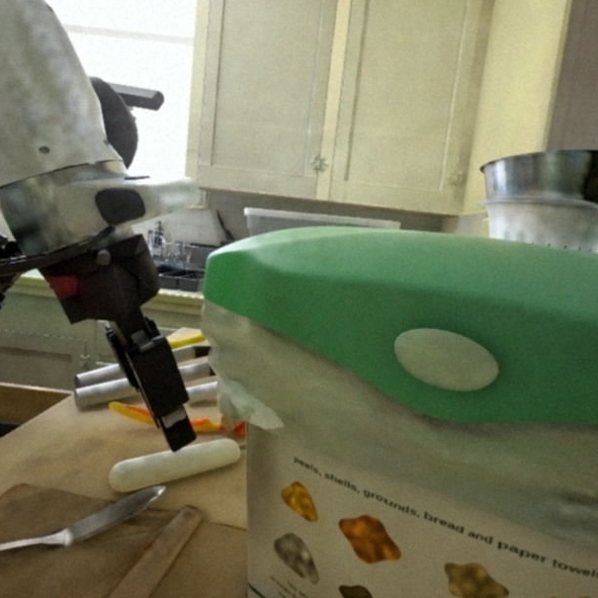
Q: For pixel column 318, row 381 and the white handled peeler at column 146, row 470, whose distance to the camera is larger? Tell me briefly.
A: The white handled peeler at column 146, row 470 is further.
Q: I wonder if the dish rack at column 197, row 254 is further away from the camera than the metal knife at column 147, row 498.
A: yes
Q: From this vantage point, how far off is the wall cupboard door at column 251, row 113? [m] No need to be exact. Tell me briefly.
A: The depth is 1.36 meters.
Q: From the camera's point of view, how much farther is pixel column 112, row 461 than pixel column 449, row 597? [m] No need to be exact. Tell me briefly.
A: About 0.22 meters.
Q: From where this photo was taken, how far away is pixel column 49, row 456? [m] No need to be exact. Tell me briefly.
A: It's 0.39 meters away.
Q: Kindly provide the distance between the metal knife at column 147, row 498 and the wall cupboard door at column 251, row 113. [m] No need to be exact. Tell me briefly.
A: 1.30 meters or so.
